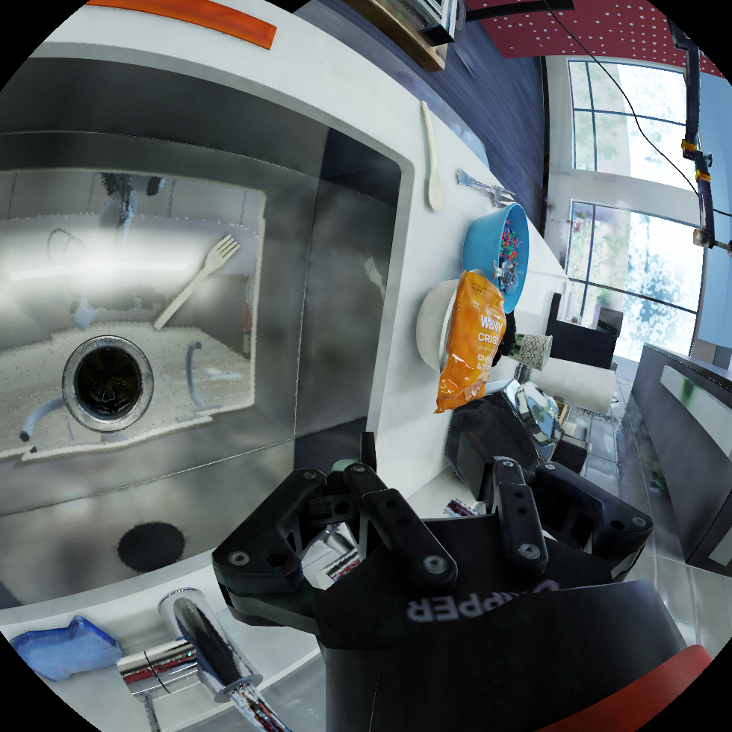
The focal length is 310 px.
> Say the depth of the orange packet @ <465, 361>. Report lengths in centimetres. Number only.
33.2
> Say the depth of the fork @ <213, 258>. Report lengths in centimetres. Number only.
33.1
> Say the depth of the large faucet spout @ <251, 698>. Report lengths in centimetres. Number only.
13.7
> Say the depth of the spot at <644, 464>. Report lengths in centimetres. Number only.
69.0
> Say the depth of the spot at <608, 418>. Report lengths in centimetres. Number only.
106.8
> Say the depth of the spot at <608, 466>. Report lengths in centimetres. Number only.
68.9
